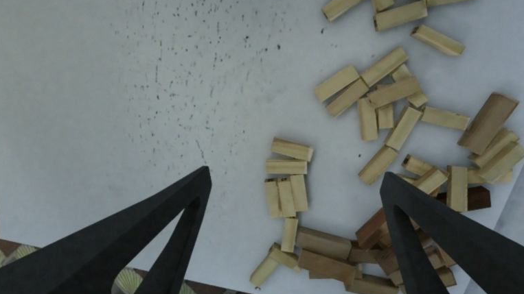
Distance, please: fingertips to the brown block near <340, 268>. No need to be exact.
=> 24 cm
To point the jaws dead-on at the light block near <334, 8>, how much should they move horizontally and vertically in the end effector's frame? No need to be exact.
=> 4 cm to the right; 7 cm up
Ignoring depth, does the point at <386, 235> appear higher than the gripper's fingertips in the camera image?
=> no
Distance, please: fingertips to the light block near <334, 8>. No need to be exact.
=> 19 cm
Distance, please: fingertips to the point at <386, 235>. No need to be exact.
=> 24 cm
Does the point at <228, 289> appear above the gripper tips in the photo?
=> no
